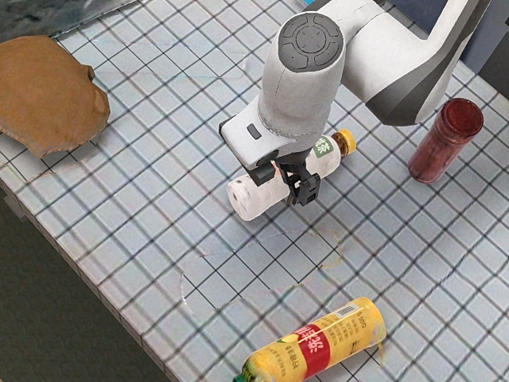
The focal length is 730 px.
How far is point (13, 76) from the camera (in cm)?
107.0
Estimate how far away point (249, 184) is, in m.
1.049
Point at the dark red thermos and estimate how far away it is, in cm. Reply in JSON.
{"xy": [425, 160], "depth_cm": 109.3}
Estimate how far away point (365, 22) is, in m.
0.814
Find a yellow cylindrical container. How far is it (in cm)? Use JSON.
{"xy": [346, 330], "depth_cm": 97.4}
